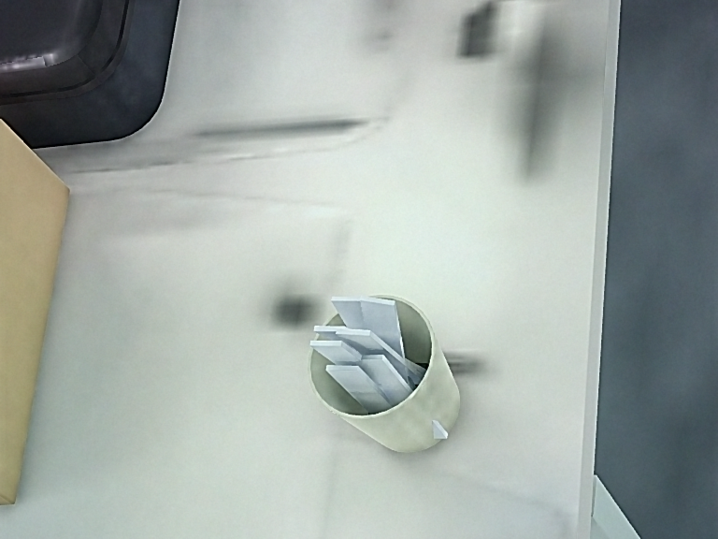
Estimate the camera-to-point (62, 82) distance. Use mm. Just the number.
1194
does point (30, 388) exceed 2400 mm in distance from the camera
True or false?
false
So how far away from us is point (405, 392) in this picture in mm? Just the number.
1024
